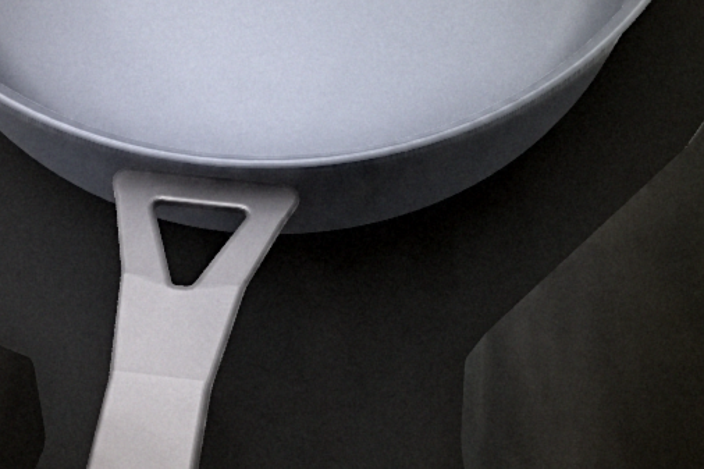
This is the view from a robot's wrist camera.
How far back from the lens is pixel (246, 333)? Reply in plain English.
The depth of pixel (246, 333) is 14.1 centimetres.
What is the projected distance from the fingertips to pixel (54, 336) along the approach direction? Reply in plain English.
Looking down the gripper's axis, the fingertips are behind pixel (54, 336) by 2.7 centimetres.
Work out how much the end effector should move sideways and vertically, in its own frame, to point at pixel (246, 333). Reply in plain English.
To line the gripper up with pixel (246, 333) in its own frame, it should move 0.4 centimetres left and 1.0 centimetres down.
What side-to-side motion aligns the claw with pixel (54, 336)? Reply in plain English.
Laterally, pixel (54, 336) lies away from the gripper tips by 3.1 centimetres left.
